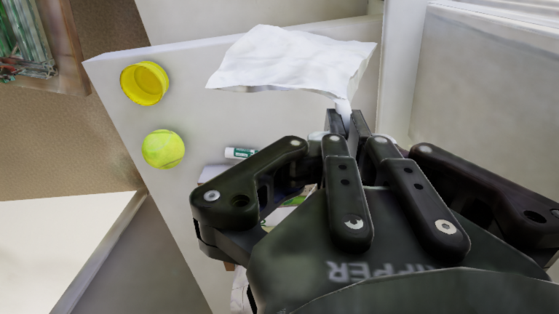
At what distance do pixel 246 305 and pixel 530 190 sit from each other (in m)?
0.459

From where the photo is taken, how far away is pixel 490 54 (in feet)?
0.632

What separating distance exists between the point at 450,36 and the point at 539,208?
20.6cm

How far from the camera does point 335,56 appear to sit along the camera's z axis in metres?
0.227

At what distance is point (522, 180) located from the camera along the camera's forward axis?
17.3 centimetres

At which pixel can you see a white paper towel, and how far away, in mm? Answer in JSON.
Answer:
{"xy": [328, 57], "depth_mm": 219}

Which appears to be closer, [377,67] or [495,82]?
[495,82]

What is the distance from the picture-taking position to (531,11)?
18.4 cm

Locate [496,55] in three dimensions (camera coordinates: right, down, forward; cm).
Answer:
(14.8, -6.9, 18.6)

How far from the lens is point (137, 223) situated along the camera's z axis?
1.683 meters

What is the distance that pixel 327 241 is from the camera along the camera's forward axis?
78 mm

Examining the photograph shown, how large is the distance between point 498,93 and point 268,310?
212 millimetres

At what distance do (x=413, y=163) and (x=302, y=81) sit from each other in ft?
0.360

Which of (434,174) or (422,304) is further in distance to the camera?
(434,174)

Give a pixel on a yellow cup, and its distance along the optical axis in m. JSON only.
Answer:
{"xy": [143, 78], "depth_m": 0.406}

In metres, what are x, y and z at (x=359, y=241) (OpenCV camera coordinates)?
(0.021, 0.022, 0.072)

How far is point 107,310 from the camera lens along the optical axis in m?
1.234

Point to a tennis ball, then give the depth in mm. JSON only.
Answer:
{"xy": [167, 155], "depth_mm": 418}

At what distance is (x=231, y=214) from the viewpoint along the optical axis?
8.6 centimetres

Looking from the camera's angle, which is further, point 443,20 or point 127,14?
point 127,14
